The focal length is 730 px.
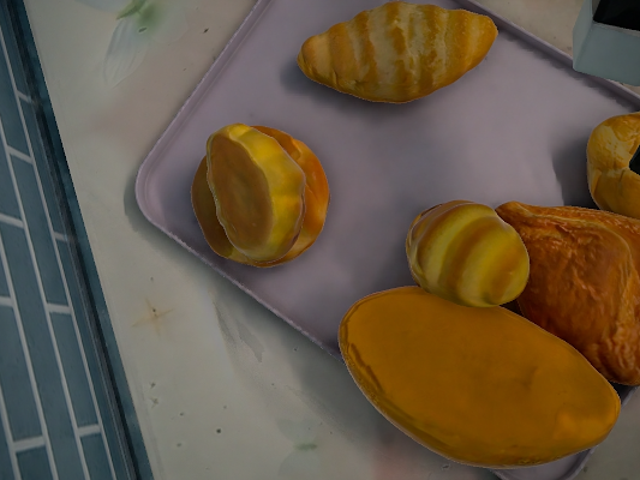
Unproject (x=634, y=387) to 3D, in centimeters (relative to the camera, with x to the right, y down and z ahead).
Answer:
(20.6, 9.6, 48.0)

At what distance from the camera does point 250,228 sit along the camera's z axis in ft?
1.610

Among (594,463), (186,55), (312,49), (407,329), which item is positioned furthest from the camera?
(186,55)

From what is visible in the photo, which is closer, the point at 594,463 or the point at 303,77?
the point at 594,463

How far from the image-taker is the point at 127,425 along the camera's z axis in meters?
0.557

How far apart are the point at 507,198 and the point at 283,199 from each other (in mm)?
162

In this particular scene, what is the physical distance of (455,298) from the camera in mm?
457

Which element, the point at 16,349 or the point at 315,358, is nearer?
the point at 16,349

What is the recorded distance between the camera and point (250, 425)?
1.738ft

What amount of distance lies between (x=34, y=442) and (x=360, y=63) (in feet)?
1.080

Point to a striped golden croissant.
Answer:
[404, 59]

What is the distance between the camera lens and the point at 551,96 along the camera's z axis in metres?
0.529

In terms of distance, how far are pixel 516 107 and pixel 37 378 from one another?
1.246 ft

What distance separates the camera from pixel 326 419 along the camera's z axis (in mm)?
522

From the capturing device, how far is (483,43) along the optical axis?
1.693ft

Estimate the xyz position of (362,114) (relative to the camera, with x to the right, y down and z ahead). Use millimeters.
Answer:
(31, -94, 548)

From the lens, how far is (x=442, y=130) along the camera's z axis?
537 mm

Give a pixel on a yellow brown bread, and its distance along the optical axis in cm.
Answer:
(273, 214), 48.3 cm

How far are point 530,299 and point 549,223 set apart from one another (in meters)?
0.051
